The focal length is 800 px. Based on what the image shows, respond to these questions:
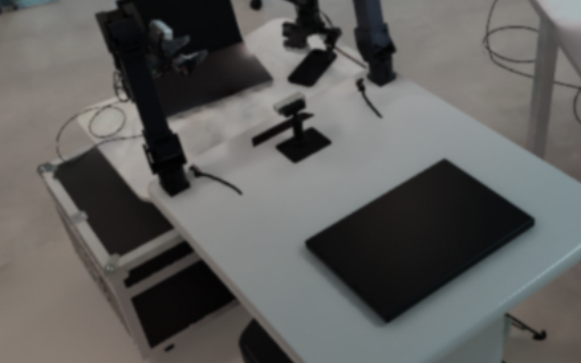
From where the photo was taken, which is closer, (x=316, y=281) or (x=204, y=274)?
(x=316, y=281)

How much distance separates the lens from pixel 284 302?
1.518 m

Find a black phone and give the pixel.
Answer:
[309, 66]

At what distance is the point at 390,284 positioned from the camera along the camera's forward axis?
1488 mm

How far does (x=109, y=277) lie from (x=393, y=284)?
0.840 meters

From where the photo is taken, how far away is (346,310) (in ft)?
4.867

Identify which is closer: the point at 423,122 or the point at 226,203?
the point at 226,203

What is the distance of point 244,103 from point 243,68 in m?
0.146

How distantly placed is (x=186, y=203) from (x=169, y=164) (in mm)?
94

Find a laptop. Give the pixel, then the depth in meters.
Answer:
[364,247], 1.569 meters

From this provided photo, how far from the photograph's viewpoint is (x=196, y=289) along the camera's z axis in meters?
2.233

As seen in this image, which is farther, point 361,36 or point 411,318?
point 361,36

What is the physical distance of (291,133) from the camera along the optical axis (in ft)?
6.285

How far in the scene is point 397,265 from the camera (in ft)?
4.988

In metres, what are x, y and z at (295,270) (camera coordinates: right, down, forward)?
(0.009, 0.177, 1.576)

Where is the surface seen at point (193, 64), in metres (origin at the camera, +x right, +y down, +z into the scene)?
(-0.240, -0.289, 1.960)

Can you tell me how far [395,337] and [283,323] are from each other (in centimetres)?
21.0

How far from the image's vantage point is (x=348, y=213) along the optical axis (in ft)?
5.506

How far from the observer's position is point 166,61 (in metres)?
1.937
